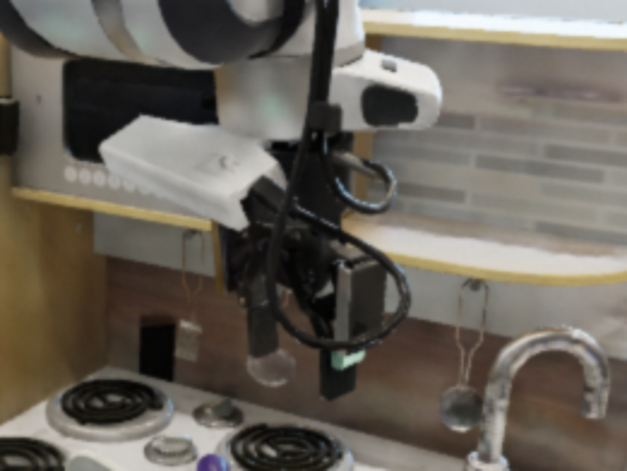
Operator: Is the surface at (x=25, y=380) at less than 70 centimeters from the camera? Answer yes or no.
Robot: No
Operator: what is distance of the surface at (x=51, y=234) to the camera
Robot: Approx. 103.8 centimeters
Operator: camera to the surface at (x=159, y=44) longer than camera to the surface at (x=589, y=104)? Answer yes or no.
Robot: No
